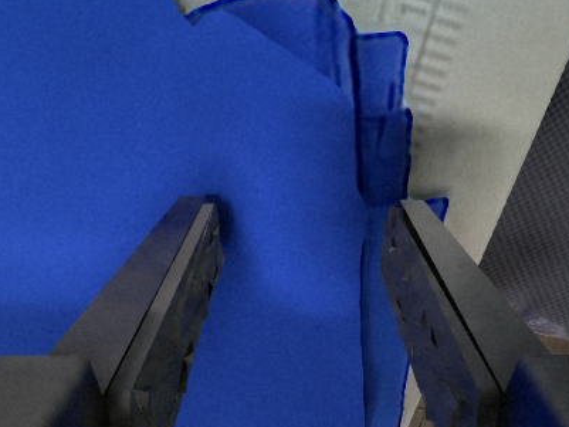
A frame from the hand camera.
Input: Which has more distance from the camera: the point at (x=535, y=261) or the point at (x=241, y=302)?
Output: The point at (x=535, y=261)
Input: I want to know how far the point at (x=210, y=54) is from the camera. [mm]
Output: 75 mm
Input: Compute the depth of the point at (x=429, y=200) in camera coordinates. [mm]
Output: 86 mm
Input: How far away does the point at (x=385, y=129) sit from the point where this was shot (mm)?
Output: 81 mm
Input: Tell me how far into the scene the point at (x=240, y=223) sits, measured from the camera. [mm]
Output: 76 mm
